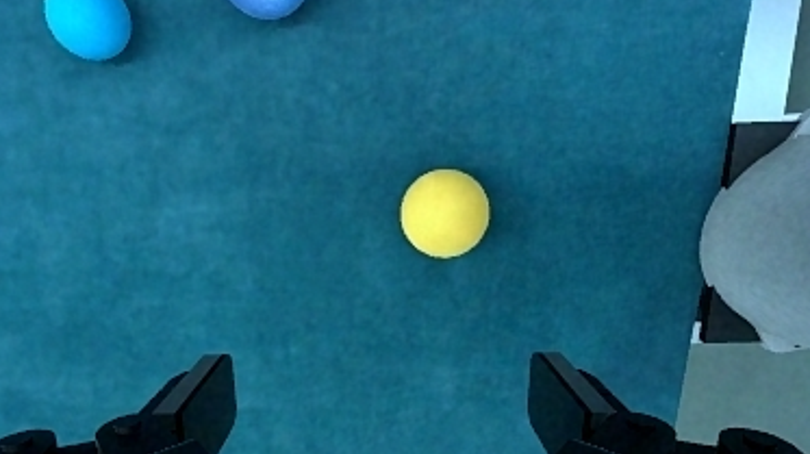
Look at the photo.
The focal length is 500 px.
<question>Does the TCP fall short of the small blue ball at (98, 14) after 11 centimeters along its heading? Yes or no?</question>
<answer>Yes.</answer>
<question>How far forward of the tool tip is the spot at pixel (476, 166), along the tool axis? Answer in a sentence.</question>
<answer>The spot at pixel (476, 166) lies ahead of the gripper tips, along the gripper axis, by 25.3 centimeters.</answer>
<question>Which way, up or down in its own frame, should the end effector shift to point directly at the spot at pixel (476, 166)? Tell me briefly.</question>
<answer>Move up.</answer>
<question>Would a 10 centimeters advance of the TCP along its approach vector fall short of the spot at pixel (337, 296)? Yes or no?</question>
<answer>Yes.</answer>
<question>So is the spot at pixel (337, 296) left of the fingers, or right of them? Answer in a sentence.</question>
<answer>With the gripper as reference, the spot at pixel (337, 296) sits to the left.</answer>
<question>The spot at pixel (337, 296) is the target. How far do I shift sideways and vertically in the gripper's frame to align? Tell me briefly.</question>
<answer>You'd move 3.3 centimeters left and 4.5 centimeters down.</answer>
